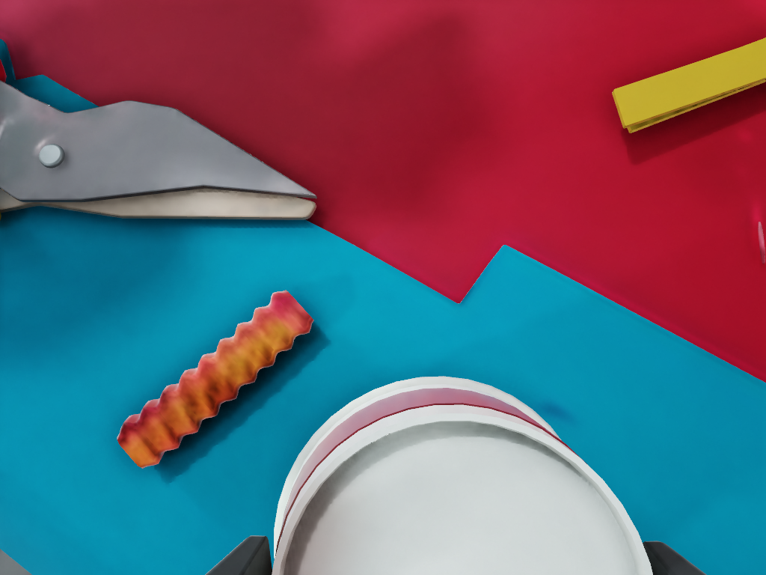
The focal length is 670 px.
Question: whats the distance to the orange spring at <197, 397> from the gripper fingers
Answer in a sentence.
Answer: The orange spring at <197, 397> is 10.2 centimeters away.

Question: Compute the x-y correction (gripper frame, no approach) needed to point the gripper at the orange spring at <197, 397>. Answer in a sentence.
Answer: Shift 6.6 centimeters left and 1.8 centimeters down.

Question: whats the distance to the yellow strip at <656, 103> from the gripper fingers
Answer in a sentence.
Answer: The yellow strip at <656, 103> is 15.2 centimeters away.

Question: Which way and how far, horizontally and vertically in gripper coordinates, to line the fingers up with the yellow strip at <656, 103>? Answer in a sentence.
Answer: Move the gripper 6.2 centimeters right and 5.6 centimeters up.

